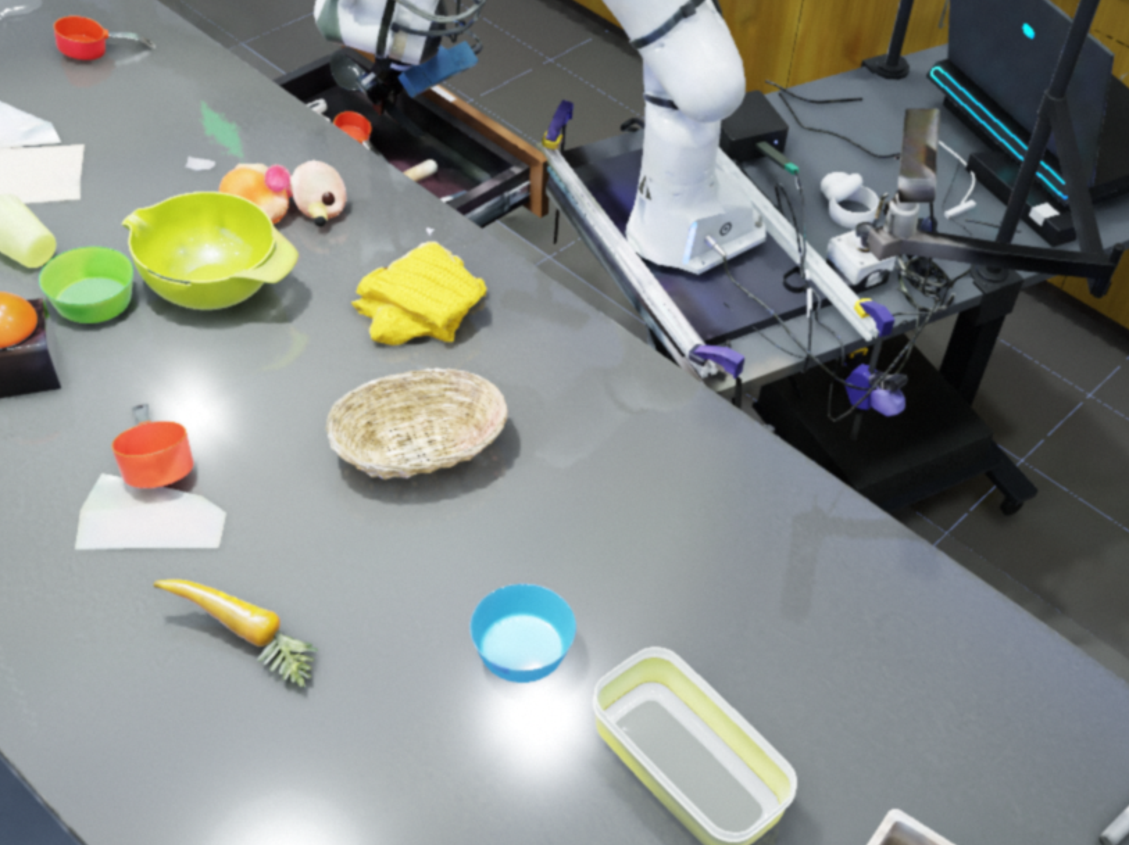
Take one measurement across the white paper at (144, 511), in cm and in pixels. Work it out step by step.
Real size ≈ 16.6 cm
Edges: (80, 511), (223, 511)
Size in pixels = 223 - 80 = 143 px
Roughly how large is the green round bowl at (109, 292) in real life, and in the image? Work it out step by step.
Real size ≈ 12.0 cm
Edges: (39, 285), (131, 285)
Size in pixels = 131 - 39 = 92 px
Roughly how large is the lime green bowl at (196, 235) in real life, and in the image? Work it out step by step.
Real size ≈ 18.9 cm
Edges: (139, 272), (273, 227)
Size in pixels = √((273 - 139)² + (272 - 227)²) = 141 px
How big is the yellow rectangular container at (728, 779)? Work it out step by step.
Real size ≈ 24.4 cm
Edges: (611, 670), (769, 828)
Size in pixels = √((769 - 611)² + (828 - 670)²) = 223 px
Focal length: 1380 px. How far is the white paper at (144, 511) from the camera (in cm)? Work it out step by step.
Depth = focal length · real size / size in pixels = 1380 · 16.6 / 143 = 160.2 cm
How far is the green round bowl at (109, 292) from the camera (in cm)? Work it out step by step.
Depth = focal length · real size / size in pixels = 1380 · 12.0 / 92 = 180.0 cm
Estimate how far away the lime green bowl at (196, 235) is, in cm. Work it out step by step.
Depth = focal length · real size / size in pixels = 1380 · 18.9 / 141 = 185.0 cm
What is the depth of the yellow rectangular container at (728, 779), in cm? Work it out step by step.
Depth = focal length · real size / size in pixels = 1380 · 24.4 / 223 = 151.0 cm
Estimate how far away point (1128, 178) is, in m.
2.312
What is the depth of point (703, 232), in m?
2.095
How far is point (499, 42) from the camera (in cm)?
398.6
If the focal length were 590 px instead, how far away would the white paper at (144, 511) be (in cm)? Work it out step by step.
Depth = focal length · real size / size in pixels = 590 · 16.6 / 143 = 68.5 cm
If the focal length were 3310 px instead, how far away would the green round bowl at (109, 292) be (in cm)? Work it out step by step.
Depth = focal length · real size / size in pixels = 3310 · 12.0 / 92 = 431.7 cm
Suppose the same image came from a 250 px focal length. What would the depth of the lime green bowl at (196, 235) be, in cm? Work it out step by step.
Depth = focal length · real size / size in pixels = 250 · 18.9 / 141 = 33.5 cm
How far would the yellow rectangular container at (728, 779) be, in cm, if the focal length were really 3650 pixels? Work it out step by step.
Depth = focal length · real size / size in pixels = 3650 · 24.4 / 223 = 399.4 cm
